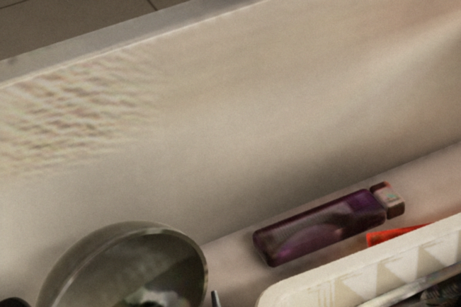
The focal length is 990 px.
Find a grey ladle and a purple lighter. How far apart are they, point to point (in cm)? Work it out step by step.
Grey ladle: pixel (134, 302), depth ≈ 44.4 cm
Purple lighter: pixel (297, 238), depth ≈ 47.9 cm
Gap in the image plane ≈ 7.9 cm
Depth gap = 47.9 − 44.4 = 3.5 cm
Total distance = √(gap in the image plane² + depth gap²) = √(7.9² + 3.5²) = 8.6 cm
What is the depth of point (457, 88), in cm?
51.7
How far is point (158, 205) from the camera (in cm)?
46.8
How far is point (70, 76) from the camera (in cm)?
40.3
